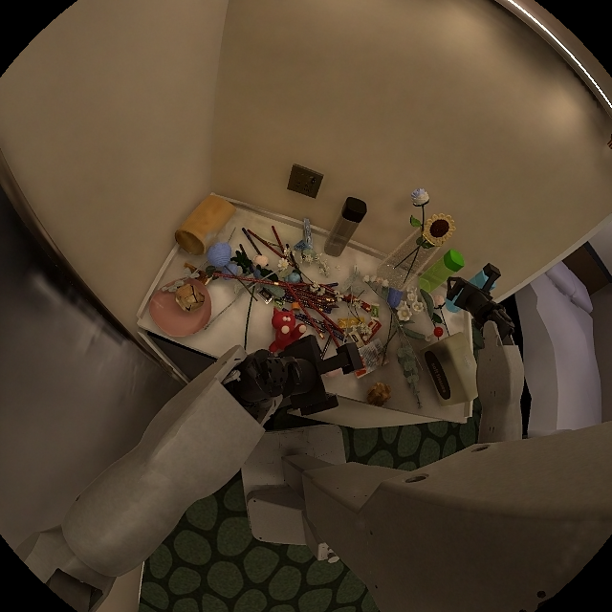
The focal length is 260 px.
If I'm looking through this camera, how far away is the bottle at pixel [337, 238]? 0.722 m
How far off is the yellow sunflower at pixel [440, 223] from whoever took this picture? 0.569 m
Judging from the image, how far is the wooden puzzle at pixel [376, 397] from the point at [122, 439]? 0.717 m
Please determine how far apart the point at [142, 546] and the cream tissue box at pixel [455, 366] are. 0.719 m
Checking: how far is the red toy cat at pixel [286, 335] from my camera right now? 0.563 m
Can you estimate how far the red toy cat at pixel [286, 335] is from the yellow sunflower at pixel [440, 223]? 0.459 m
